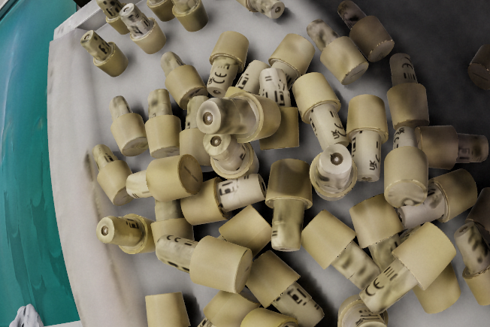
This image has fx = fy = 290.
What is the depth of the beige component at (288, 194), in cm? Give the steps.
Real size ≈ 4.1 cm
Endpoints: (288, 158), (288, 251)
Size in pixels = 251 - 158 = 93 px
Depth = focal length * real size / size in pixels = 290 * 4.1 / 93 = 12.8 cm
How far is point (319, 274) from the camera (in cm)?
12.2
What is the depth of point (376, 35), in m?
0.132
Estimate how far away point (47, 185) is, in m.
0.203
